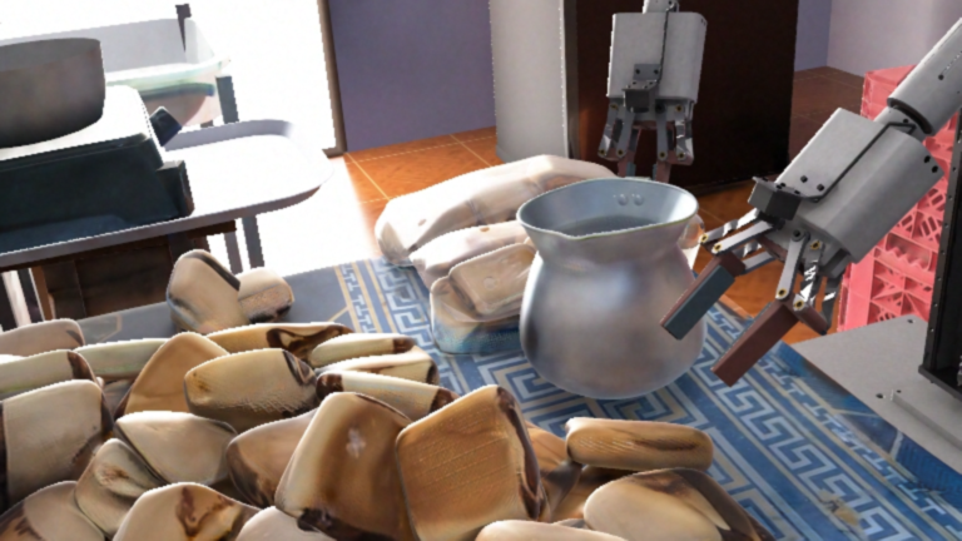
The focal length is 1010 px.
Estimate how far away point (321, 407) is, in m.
0.692
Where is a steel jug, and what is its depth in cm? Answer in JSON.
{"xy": [590, 341], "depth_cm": 85.9}
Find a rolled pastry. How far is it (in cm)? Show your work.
Pixel: (266, 395)
Endpoints: (187, 407), (312, 371)
Size in the image = √((312 − 187)² + (407 − 371)²) = 130 px
Real size ≈ 9.9 cm
Depth = focal length × real size / size in the image = 1010 × 9.9 / 130 = 76.9 cm
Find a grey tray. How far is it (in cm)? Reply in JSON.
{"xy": [253, 167], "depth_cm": 141.4}
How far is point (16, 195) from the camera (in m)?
1.162
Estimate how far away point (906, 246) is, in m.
2.045
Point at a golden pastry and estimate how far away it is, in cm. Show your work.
Pixel: (664, 448)
Endpoints: (566, 441), (713, 450)
Size in the image = √((713 − 566)² + (450 − 441)²) = 147 px
Real size ≈ 11.4 cm
Depth = focal length × real size / size in the image = 1010 × 11.4 / 147 = 78.3 cm
